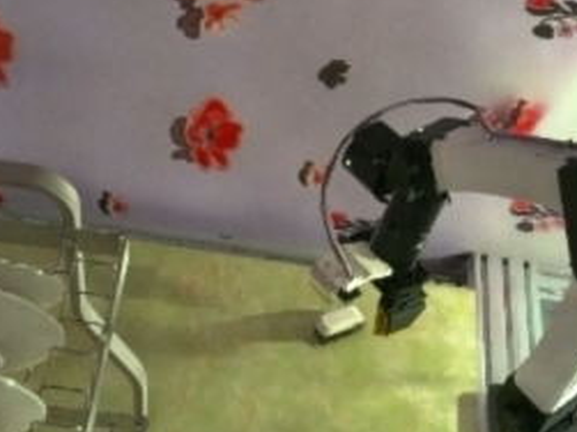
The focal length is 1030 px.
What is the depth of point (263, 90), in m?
1.203
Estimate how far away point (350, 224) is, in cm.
137.1
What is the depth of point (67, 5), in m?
1.116
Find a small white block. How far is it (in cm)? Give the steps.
Location: (334, 327)
Opposite edges: (314, 335), (360, 312)
Size in the image = √((360 - 314)² + (335 - 312)²) = 51 px
Actual size ≈ 6.2 cm
Distance from the camera = focal length · actual size / size in the image = 1030 · 6.2 / 51 = 125.2 cm
